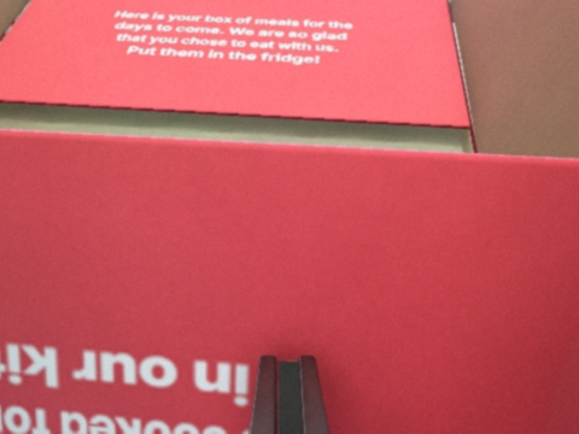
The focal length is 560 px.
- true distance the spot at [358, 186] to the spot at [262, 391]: 5.0 cm.
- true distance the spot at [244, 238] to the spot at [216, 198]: 1.1 cm.
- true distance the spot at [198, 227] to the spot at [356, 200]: 3.8 cm.
